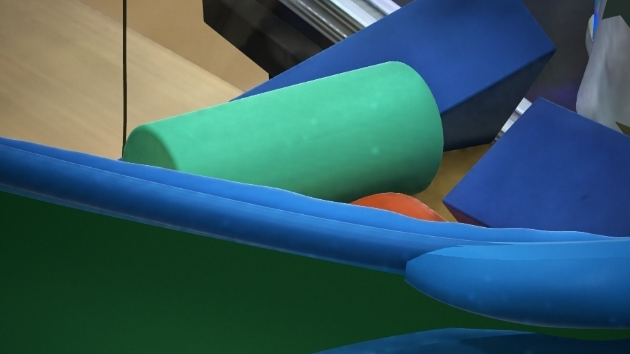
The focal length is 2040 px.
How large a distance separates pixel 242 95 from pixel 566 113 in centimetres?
10.9

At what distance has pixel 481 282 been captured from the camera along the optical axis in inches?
11.12

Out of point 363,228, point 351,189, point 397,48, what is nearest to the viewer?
point 363,228

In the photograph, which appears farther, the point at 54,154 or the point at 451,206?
the point at 451,206

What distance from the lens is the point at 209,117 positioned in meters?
0.506

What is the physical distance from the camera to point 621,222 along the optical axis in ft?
1.501

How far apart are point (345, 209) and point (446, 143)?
0.964 feet

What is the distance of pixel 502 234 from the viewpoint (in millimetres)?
291

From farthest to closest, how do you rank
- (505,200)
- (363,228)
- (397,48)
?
(397,48), (505,200), (363,228)

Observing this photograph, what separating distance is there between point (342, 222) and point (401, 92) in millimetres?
239

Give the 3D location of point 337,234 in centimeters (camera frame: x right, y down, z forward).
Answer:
(0.3, 0.8, 28.7)

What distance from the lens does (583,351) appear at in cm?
30.2

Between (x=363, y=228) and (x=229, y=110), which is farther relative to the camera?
(x=229, y=110)

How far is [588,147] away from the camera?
481mm

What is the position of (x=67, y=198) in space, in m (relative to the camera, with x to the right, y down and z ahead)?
(-0.036, 0.003, 0.294)

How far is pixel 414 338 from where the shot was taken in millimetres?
299

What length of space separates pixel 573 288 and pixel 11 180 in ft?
0.269

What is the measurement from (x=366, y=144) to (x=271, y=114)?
0.026m

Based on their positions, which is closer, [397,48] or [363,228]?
[363,228]

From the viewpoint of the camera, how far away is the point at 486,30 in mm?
572

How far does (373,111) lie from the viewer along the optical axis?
519 millimetres

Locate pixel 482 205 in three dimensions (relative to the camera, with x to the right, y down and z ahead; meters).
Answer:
(0.040, 0.007, 0.488)

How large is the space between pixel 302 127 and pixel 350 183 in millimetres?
20
